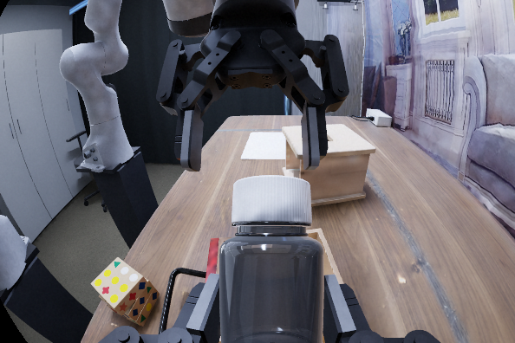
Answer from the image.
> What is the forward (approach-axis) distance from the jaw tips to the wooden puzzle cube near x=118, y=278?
75 mm
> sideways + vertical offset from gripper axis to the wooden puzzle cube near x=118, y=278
183 mm left and 87 mm down
